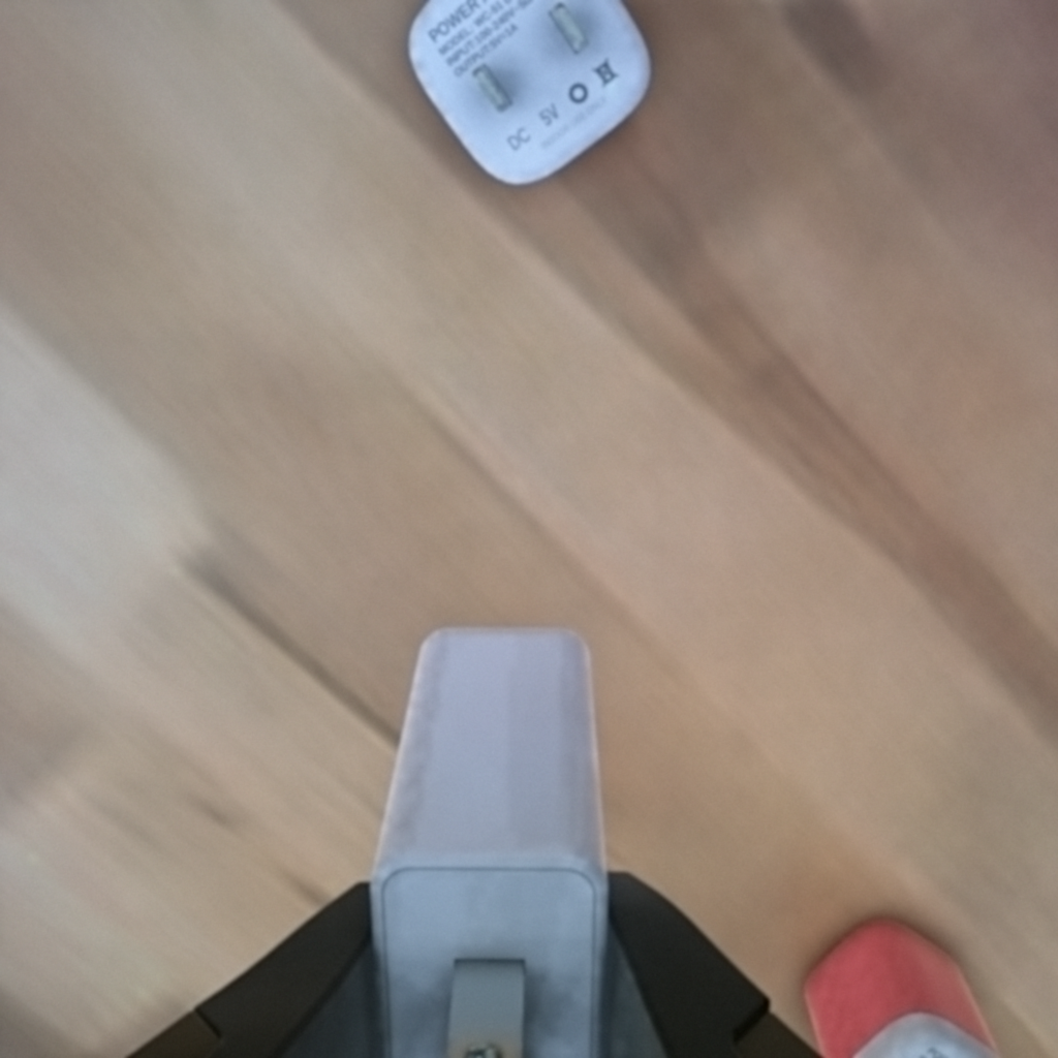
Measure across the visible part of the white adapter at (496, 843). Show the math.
Physical size: about 2.1 cm
Opposite edges: (379, 843), (604, 843)
Size in pixels = 604 - 379 = 225 px
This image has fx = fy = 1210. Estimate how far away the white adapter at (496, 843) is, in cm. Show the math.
Depth = focal length * physical size / size in pixels = 1210 * 2.1 / 225 = 11.3 cm
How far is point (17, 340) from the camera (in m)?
0.218
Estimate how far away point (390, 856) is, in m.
0.110
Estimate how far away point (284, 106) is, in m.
0.204
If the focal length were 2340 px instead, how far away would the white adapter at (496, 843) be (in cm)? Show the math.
Depth = focal length * physical size / size in pixels = 2340 * 2.1 / 225 = 21.8 cm
